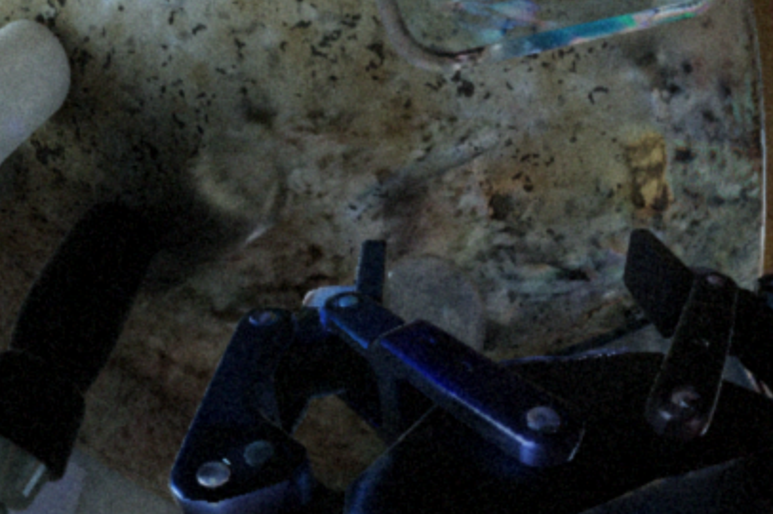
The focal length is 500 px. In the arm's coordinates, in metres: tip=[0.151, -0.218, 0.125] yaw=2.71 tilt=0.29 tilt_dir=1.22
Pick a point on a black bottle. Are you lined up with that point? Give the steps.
Black bottle: pixel (75, 296)
Spot straight below the gripper: (460, 82)
Error right in the picture ≈ -0.237 m
Error up in the picture ≈ -0.076 m
Picture right, in the arm's axes = (cos(yaw), sin(yaw)) = (cos(2.71), sin(2.71)) = (-0.908, 0.418)
Picture up, in the arm's axes = (-sin(yaw), cos(yaw)) = (-0.418, -0.908)
Move = error right × picture right + error up × picture up = -0.237 × (-0.908, 0.418) + (-0.076) × (-0.418, -0.908) = (0.247, -0.030) m
New position = tip + move = (0.151, -0.218) + (0.247, -0.030) = (0.398, -0.248) m
Distance to move = √(0.247² + (-0.030)²) = 0.249 m
Lined up (within 0.02 m)? 0.249 ≥ 0.02, so no
